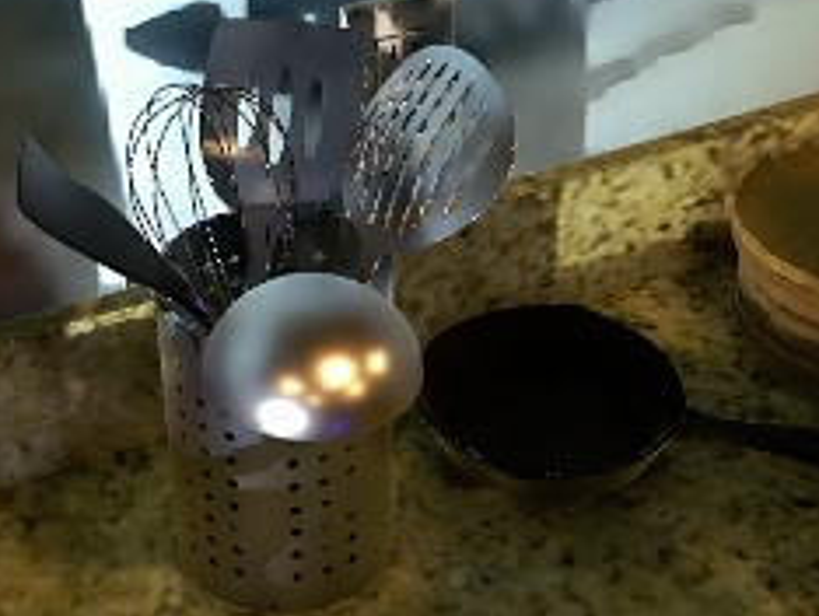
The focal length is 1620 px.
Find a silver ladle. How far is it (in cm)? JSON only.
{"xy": [313, 372], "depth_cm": 63.8}
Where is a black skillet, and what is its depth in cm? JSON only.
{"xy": [600, 393], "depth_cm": 97.9}
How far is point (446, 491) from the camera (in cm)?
91.7
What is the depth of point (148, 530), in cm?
89.9
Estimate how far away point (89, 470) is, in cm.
94.2
